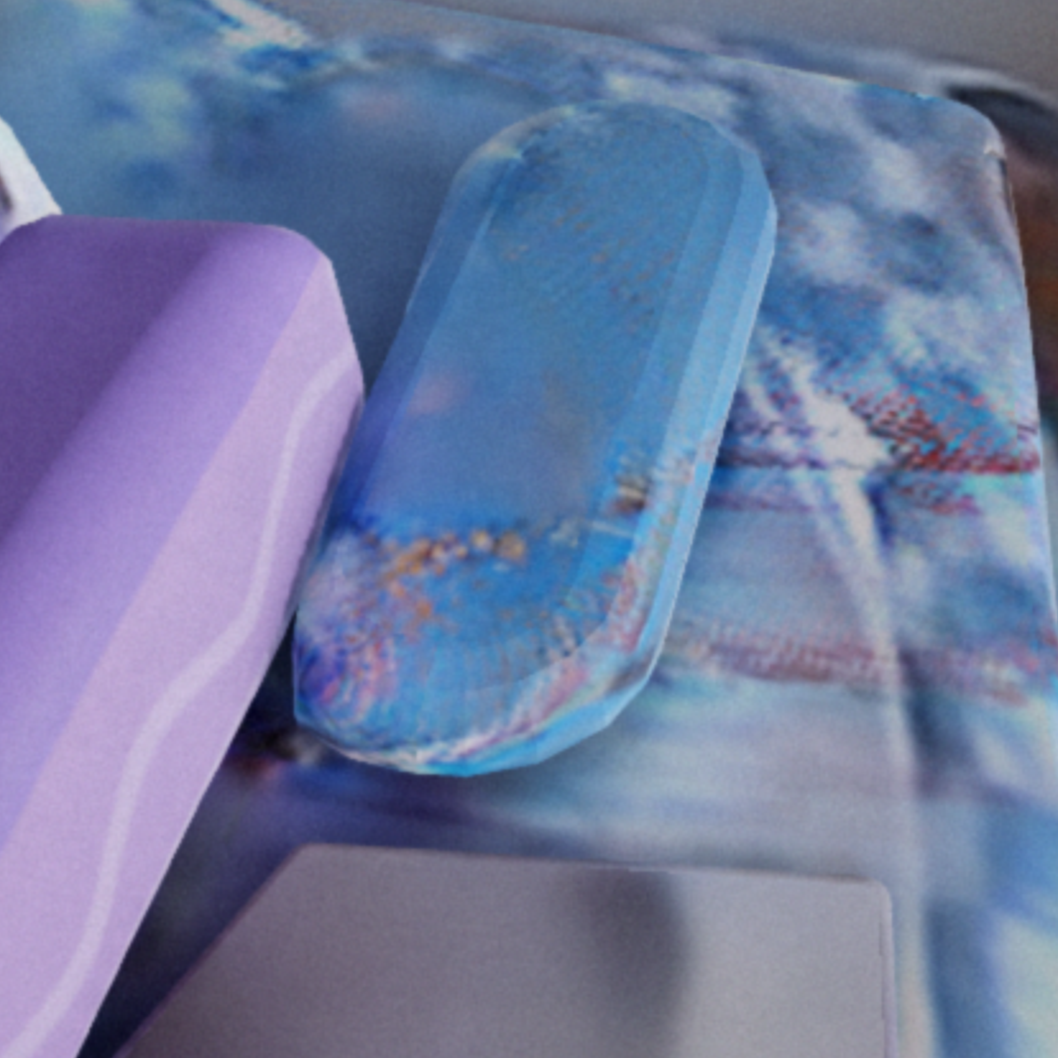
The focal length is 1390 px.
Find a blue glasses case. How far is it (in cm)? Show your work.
Position in the image: (517, 346)
Edges: (370, 392), (707, 488)
Size in pixels = √((707 − 370)² + (488 − 392)²) = 350 px
Physical size ≈ 5.9 cm
Depth = focal length × physical size ÷ size in pixels = 1390 × 5.9 ÷ 350 = 23.4 cm
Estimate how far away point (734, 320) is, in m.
0.24
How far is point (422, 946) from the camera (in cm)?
20.3
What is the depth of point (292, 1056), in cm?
19.5
